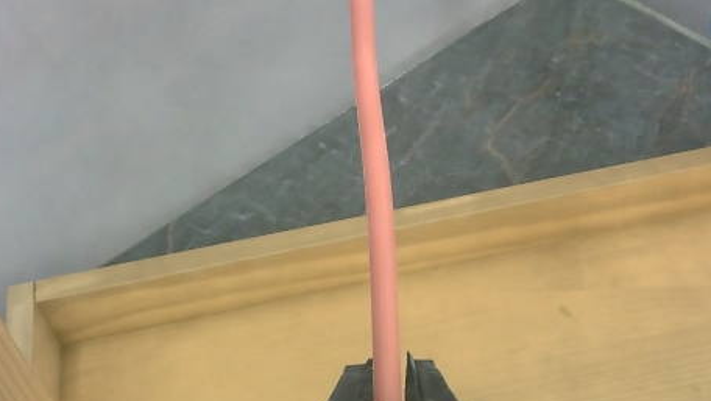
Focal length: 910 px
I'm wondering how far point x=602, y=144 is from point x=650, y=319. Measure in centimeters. Approx. 15.6 cm.
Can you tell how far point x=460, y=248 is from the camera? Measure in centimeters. Approx. 58.0 cm.
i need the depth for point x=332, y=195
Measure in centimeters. Approx. 64.3 cm.
